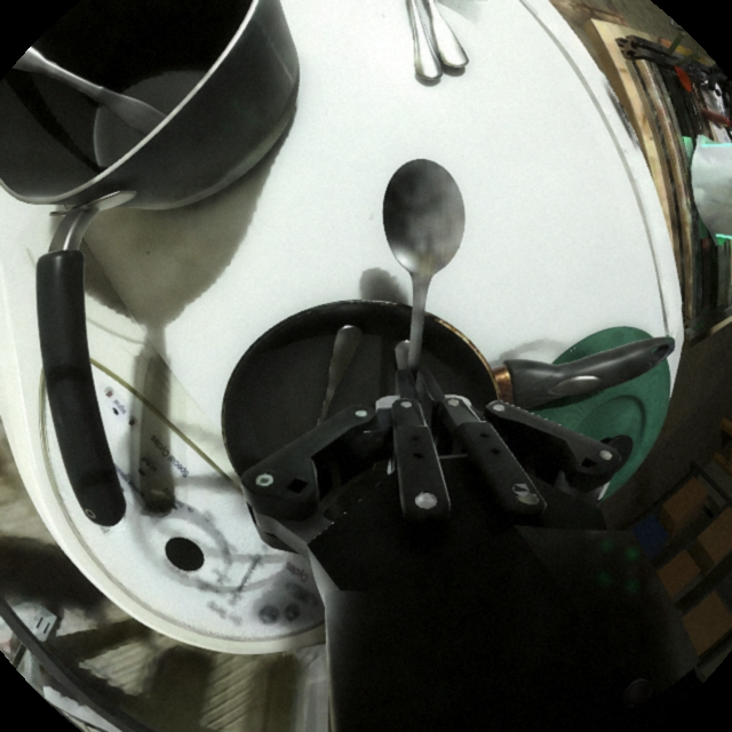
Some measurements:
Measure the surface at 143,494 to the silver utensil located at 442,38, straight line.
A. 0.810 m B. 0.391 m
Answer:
B
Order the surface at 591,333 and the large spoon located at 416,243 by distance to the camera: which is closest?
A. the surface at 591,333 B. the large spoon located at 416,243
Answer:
B
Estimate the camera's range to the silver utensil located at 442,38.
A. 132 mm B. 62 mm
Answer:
A
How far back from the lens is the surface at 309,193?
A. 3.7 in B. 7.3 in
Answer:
B
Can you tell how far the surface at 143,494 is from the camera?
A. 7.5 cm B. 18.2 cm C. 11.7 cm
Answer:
B
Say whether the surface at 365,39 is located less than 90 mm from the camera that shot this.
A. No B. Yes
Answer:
A
